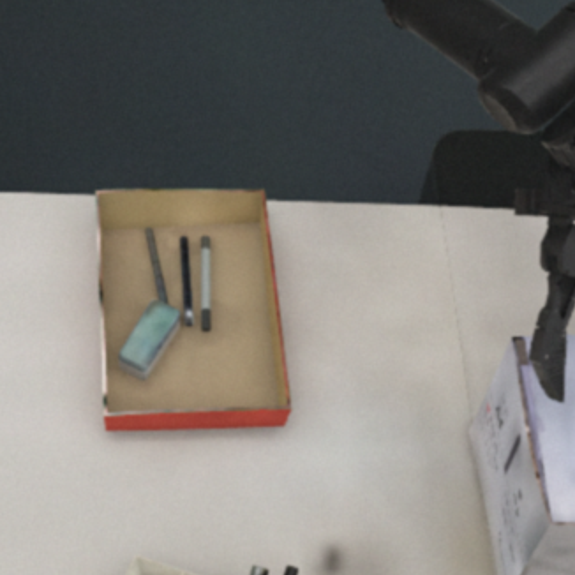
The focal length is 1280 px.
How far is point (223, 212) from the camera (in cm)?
173.9
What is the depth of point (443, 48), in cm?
132.7
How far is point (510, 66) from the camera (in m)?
1.249
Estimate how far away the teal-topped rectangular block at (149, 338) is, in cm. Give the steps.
Real size ~ 10.3 cm
Edge pixels: (128, 373), (170, 305)
Size in the image = sqrt((170 - 128)**2 + (373 - 305)**2) = 80 px
Distance = focal length * real size / size in the image = 1280 * 10.3 / 80 = 164.8 cm
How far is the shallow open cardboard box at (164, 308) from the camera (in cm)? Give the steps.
Real size ~ 23.2 cm
Edge pixels: (100, 311), (278, 304)
Size in the image = sqrt((278 - 100)**2 + (311 - 304)**2) = 178 px
Distance = focal length * real size / size in the image = 1280 * 23.2 / 178 = 166.8 cm
